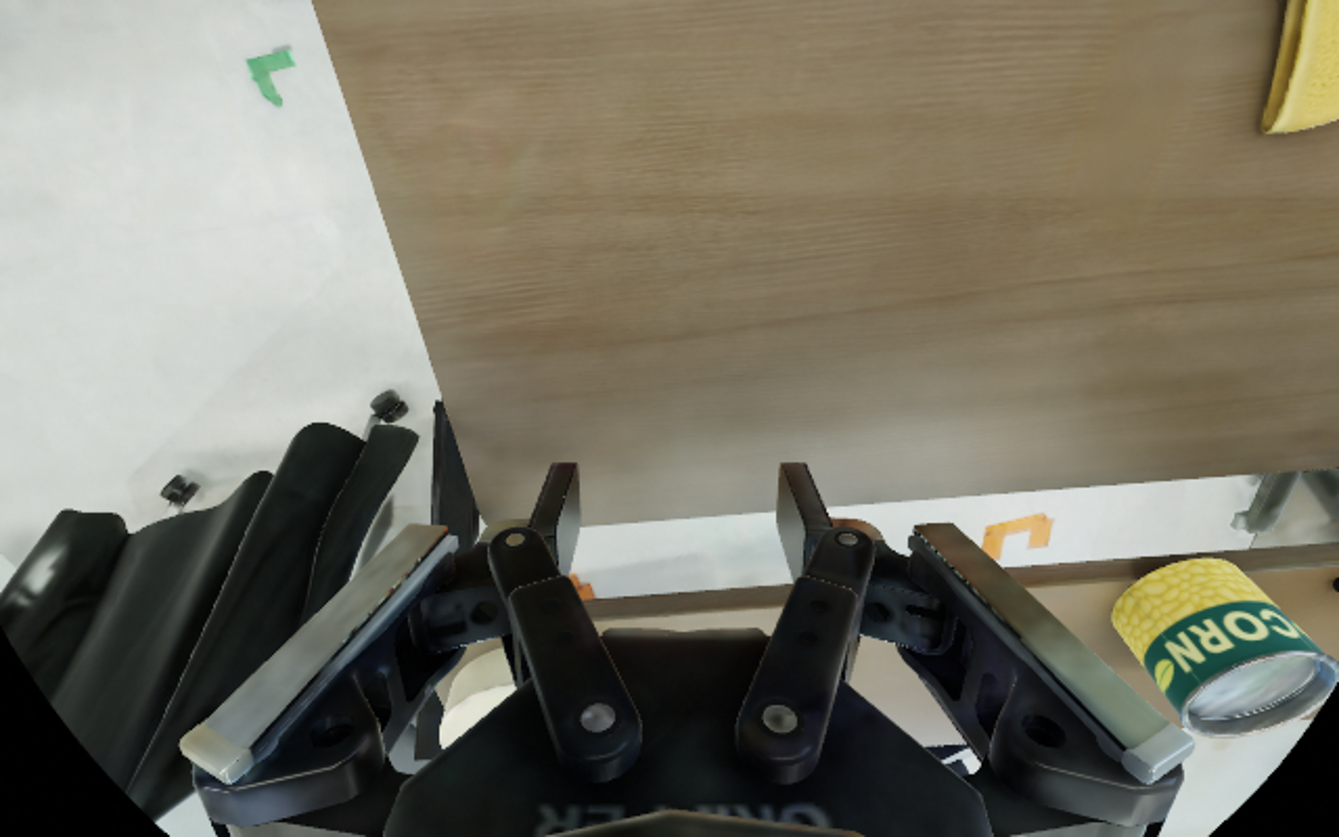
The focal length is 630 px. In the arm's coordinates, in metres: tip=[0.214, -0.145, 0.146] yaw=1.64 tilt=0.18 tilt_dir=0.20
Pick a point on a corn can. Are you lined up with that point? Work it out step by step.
Corn can: pixel (1214, 649)
Spot straight below the gripper: (665, 257)
Offset right in the image ≈ 0.240 m
Offset up in the image ≈ -0.121 m
Image right, in the arm's axes = (cos(yaw), sin(yaw)) = (cos(1.64), sin(1.64)) = (-0.069, 0.998)
Image up, in the arm's axes = (-sin(yaw), cos(yaw)) = (-0.998, -0.069)
Move = offset right × image right + offset up × image up = 0.240 × (-0.069, 0.998) + (-0.121) × (-0.998, -0.069) = (0.104, 0.248) m
Goal = tip + move = (0.214, -0.145) + (0.104, 0.248) = (0.318, 0.103) m
Length of the move = √(0.104² + 0.248²) = 0.269 m
Lined up (within 0.02 m)? 0.269 ≥ 0.02, so no
